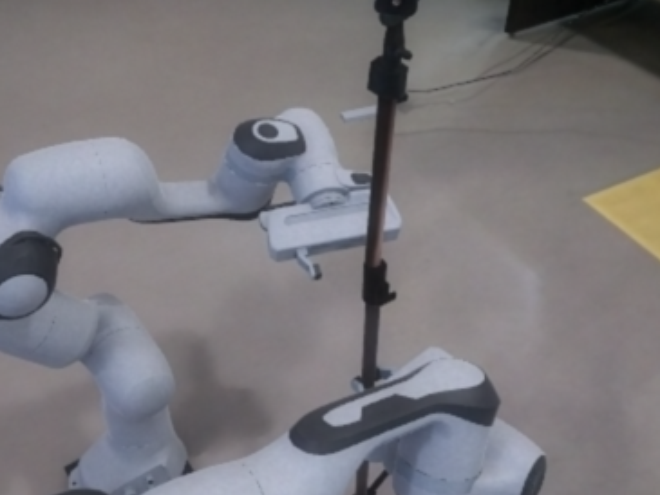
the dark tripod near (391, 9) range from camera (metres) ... 0.65
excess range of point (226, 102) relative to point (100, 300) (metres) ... 1.25
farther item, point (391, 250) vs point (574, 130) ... point (574, 130)
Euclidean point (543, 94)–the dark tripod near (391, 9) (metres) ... 2.00
